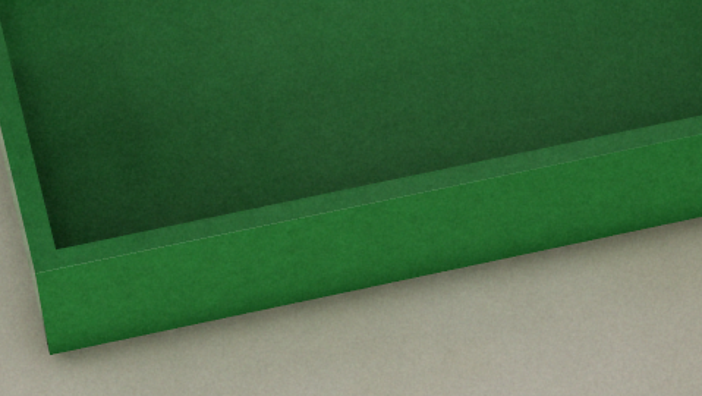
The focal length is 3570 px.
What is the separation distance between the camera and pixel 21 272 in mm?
1161

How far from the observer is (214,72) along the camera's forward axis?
1.213 metres

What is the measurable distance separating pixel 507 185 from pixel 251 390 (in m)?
0.104

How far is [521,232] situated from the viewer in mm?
1145

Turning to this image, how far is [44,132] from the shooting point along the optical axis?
1198 mm

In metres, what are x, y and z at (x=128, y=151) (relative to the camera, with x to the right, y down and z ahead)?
(-0.074, -0.015, 1.190)

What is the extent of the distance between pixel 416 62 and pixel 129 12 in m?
0.104

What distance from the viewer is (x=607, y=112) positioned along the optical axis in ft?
3.904

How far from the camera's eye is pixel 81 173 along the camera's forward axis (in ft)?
3.884

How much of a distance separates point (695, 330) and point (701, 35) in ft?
0.425

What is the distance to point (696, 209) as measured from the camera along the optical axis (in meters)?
1.157

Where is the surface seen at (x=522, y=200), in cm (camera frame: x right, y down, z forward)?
(5.5, 0.1, 113.4)

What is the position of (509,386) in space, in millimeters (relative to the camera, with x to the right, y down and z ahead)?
(50, 59, 1116)

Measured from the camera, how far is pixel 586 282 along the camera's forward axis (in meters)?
1.144

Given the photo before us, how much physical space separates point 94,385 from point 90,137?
4.16 inches

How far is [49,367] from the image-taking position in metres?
1.132
